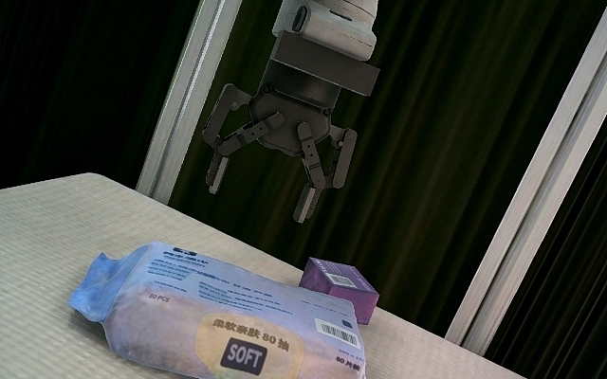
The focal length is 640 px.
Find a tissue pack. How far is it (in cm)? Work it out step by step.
Position in the image: (280, 328)
Endpoints: (82, 282), (365, 367)
Size in the image = sqrt((365 - 82)^2 + (367 - 282)^2) = 295 px
Actual size: about 24.6 cm
Depth = focal length * actual size / size in the image = 640 * 24.6 / 295 = 53.4 cm
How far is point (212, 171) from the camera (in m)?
0.617
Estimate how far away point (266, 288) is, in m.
0.570
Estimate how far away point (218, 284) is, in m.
0.543
